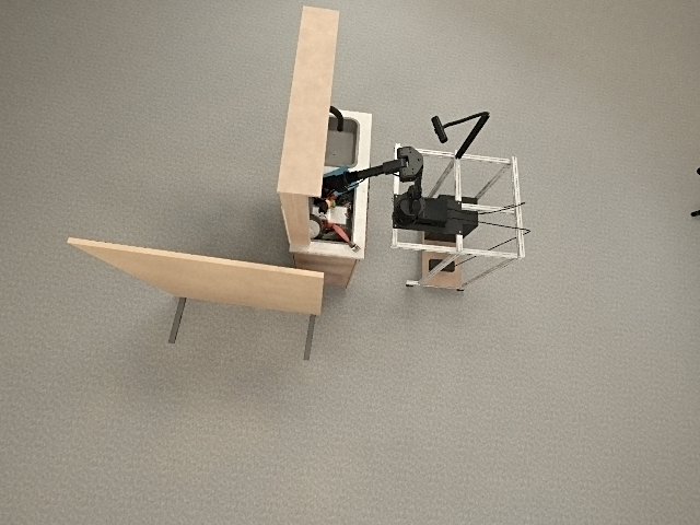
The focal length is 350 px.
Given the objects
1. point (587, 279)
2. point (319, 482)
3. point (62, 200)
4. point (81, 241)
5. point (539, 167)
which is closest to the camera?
point (81, 241)

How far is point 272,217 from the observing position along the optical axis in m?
2.051

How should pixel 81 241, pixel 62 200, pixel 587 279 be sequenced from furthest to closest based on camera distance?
pixel 587 279, pixel 62 200, pixel 81 241

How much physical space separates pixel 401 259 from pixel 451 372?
680mm

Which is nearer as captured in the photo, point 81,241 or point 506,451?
point 81,241

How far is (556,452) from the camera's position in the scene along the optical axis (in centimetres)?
182.3

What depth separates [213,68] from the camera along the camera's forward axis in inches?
91.02

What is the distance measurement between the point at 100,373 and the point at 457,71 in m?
2.897

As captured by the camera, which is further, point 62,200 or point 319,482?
point 62,200

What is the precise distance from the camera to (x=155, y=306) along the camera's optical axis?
1.845 m

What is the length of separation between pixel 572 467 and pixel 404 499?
90.7 centimetres

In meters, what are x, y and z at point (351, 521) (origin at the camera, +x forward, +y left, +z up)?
(1.650, -0.008, -1.230)

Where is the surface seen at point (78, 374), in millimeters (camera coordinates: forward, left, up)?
(1719, 1346, -555)

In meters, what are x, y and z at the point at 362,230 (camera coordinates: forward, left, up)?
(1.344, -0.049, 0.125)

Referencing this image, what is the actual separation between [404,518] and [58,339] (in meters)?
1.933

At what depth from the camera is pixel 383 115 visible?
233.1cm

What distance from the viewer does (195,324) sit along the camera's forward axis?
1838mm

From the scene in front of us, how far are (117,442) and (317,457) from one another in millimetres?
955

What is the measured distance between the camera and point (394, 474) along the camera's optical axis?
1.724m

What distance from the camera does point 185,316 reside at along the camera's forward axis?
72.63 inches

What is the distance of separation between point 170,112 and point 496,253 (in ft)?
6.894

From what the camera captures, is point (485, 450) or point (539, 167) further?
point (539, 167)

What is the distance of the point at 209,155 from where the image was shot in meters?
2.126
